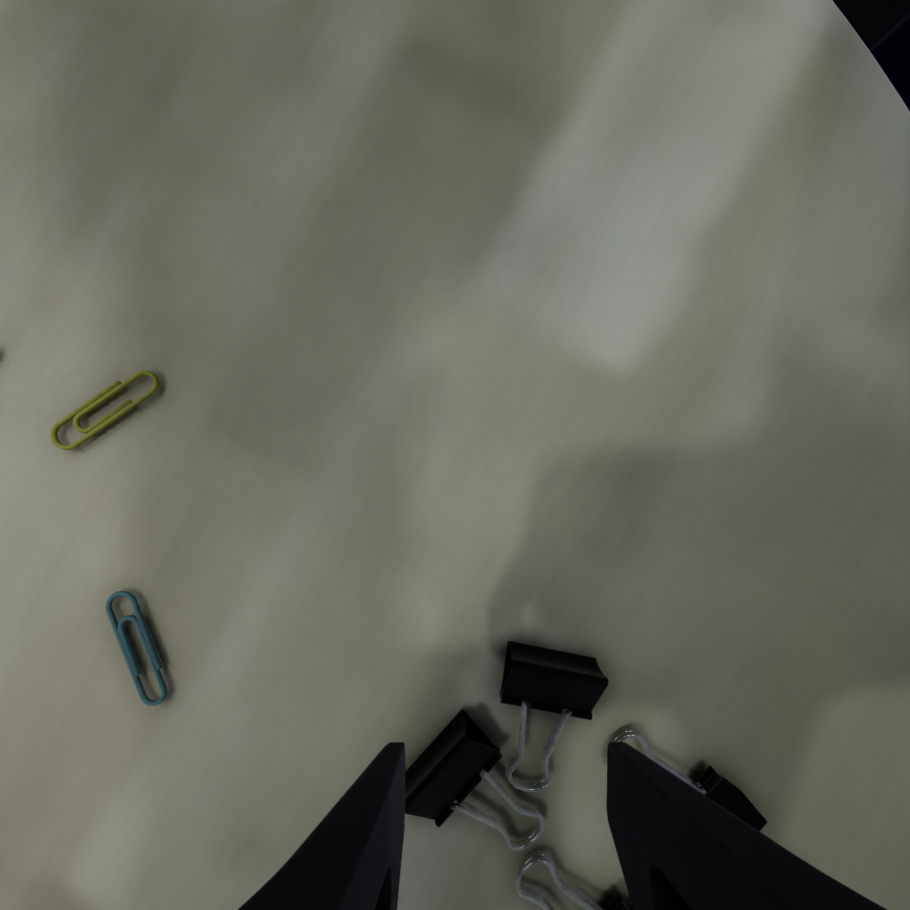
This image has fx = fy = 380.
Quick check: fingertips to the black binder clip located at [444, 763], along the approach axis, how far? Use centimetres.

Around 3cm.

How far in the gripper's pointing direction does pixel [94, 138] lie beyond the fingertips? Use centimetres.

Around 5cm.

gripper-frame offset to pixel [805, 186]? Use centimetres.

9cm right, 13cm up and 5cm forward.

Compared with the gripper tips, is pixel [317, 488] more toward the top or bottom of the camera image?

Top.

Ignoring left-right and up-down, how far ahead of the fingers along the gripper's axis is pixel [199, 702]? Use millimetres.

Around 41mm.

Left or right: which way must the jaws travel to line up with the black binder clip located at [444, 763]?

Left.

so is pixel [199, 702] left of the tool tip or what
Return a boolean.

True

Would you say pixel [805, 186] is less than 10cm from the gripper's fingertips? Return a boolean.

False

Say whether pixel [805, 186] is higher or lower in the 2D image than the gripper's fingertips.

Higher.

